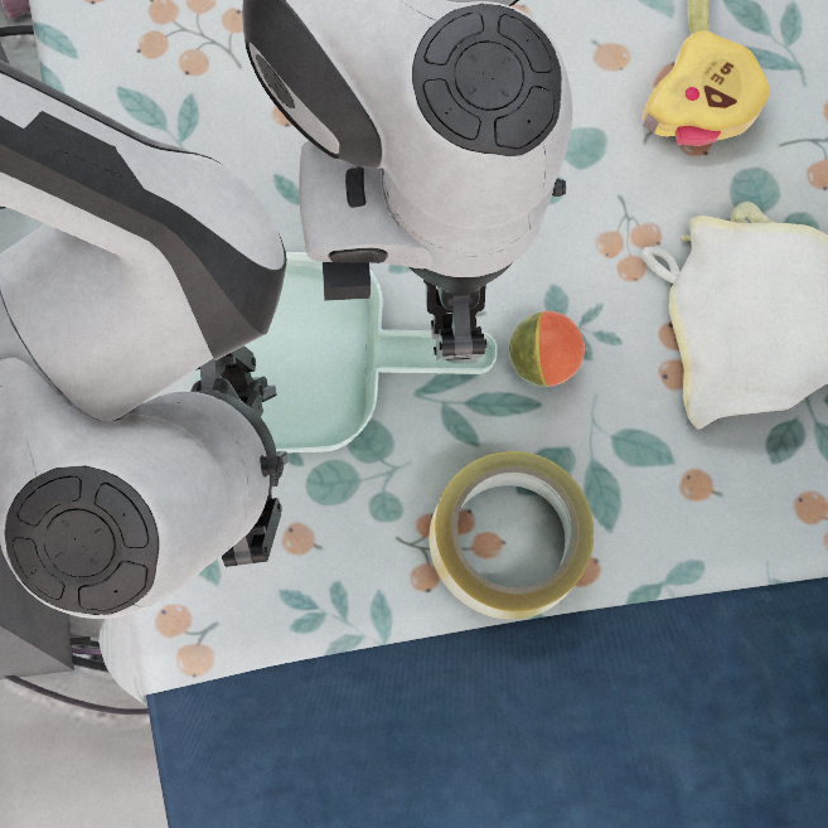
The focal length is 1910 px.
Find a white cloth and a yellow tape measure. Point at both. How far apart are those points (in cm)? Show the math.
White cloth: at (729, 329), depth ≈ 126.2 cm
Yellow tape measure: at (708, 93), depth ≈ 129.2 cm
Gap across the image ≈ 16.0 cm
Depth gap = 129.2 − 126.2 = 3.0 cm
Distance = √(gap across the image² + depth gap²) = √(16.0² + 3.0²) = 16.3 cm
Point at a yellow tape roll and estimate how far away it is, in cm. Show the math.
Position in the image: (445, 537)
Edge pixels: (452, 593), (570, 475)
Apparent size = √((570 − 452)² + (593 − 475)²) = 167 px
Real size ≈ 10.7 cm
Distance = focal length × real size / apparent size = 1910 × 10.7 / 167 = 122.4 cm
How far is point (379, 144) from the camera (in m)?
0.916
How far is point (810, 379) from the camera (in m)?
1.239
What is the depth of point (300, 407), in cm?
127.1
